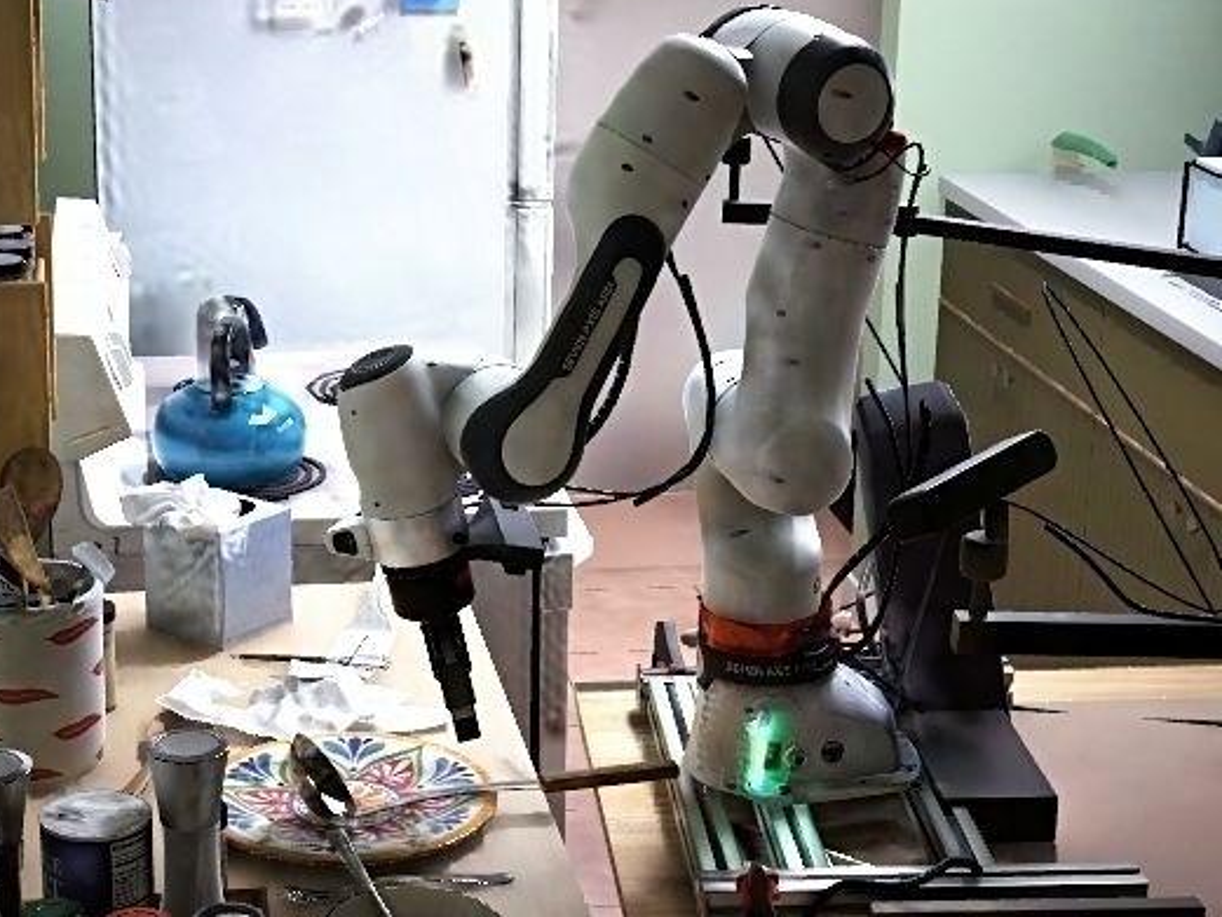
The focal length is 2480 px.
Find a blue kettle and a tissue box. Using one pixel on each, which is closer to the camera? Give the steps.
Blue kettle: pixel (273, 435), depth ≈ 308.8 cm
Tissue box: pixel (198, 578), depth ≈ 259.7 cm
Comparison: 259.7 < 308.8
Answer: tissue box
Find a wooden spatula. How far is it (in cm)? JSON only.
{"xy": [26, 557], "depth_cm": 221.1}
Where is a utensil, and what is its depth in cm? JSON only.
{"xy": [306, 758], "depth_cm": 222.3}
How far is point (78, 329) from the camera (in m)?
2.910
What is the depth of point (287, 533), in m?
2.648
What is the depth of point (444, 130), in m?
3.725
